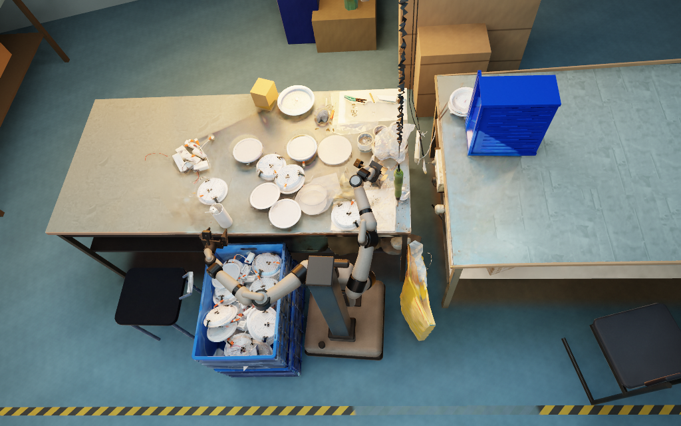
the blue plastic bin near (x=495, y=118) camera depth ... 7 feet.
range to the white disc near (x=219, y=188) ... 8 feet.
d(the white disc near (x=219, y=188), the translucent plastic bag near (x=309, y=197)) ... 2 feet.
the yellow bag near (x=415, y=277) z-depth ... 8 feet.
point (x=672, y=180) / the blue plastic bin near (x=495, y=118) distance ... 3 feet.
